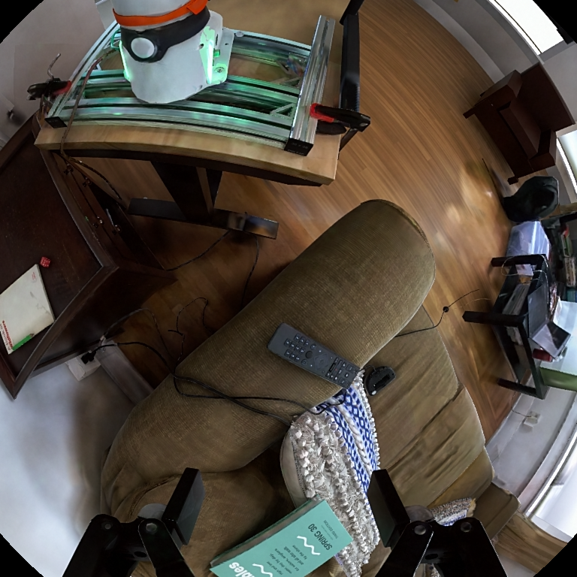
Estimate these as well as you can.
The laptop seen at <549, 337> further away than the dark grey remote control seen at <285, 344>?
Yes
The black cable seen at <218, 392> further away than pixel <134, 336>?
No
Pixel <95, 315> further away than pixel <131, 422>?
Yes
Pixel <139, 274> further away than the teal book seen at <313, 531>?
Yes
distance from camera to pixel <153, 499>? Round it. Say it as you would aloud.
Twenty-nine centimetres
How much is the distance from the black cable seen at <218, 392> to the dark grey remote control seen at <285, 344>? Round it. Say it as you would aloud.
Thirteen centimetres
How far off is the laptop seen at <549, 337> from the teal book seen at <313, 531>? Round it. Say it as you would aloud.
One hundred forty-one centimetres
